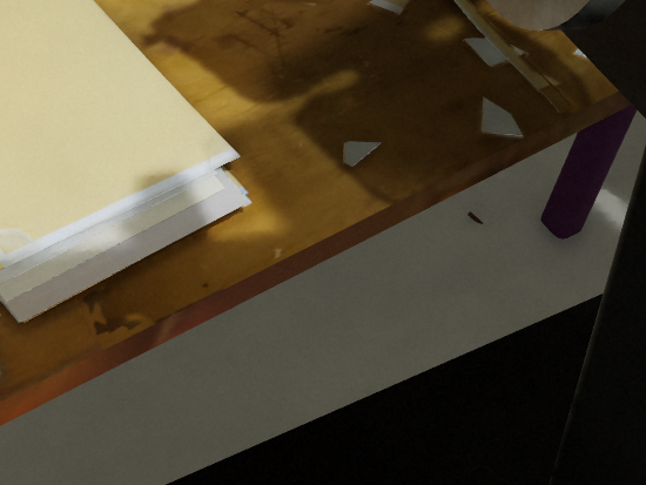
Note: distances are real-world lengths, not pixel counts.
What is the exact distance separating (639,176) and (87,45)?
34.1 cm

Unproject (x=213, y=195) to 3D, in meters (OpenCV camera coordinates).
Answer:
(-0.062, -0.027, 1.040)

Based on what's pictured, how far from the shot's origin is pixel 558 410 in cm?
149.4

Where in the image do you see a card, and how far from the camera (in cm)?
(24, 300), 98.1 cm

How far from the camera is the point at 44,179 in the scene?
103.5cm

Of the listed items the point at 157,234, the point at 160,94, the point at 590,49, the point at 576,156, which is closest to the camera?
the point at 590,49

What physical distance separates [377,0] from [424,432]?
431mm

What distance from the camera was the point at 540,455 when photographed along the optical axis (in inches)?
57.60

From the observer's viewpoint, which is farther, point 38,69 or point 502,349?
point 502,349

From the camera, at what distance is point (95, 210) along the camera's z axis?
1022 millimetres

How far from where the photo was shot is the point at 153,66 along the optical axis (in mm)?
1102

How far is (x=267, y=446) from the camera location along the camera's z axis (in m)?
1.45

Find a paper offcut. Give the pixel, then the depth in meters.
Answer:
(495, 54), 1.143 meters

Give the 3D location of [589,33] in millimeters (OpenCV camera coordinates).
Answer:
(125, -98, 866)

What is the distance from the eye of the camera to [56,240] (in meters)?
1.01

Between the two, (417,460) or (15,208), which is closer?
(15,208)

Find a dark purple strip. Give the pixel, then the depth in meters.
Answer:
(578, 174), 1.971 meters

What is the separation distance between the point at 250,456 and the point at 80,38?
17.67 inches

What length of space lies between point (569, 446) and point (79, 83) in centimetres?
39.2

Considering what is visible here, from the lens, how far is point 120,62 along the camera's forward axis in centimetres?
110.2
